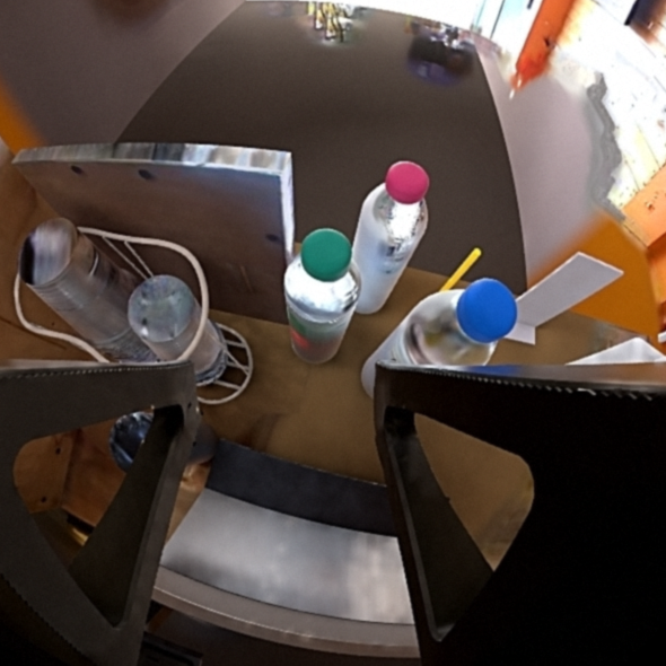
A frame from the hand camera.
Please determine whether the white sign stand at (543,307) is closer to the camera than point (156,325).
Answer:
no
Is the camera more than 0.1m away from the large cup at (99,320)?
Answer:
yes
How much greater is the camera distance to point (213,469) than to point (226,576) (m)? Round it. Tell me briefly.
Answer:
Point (213,469) is farther by 0.10m.
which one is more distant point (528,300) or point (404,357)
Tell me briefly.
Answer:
It's point (528,300).
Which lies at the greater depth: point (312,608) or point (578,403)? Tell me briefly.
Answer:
That's point (312,608).
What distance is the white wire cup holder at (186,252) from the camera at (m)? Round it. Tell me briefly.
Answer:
Its depth is about 0.19m.
